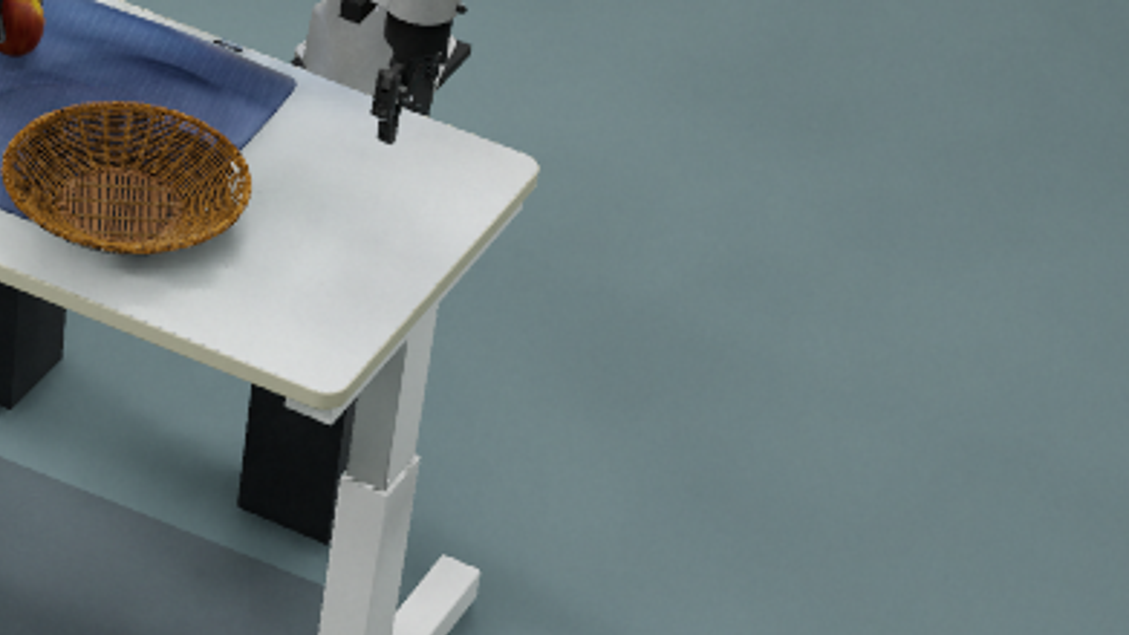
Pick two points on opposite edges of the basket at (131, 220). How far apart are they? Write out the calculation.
Physical span: about 28.6 cm
Edge pixels: (2, 177), (250, 177)
Span in the image = 250 - 2 = 248 px
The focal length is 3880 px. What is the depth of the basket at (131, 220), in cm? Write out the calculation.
Distance from the camera = focal length * physical span / span in the image = 3880 * 28.6 / 248 = 447.5 cm
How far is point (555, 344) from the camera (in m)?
5.66
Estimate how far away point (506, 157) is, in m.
4.67
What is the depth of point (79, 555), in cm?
519.3
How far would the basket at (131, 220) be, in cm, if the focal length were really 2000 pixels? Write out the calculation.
Distance from the camera = focal length * physical span / span in the image = 2000 * 28.6 / 248 = 230.6 cm
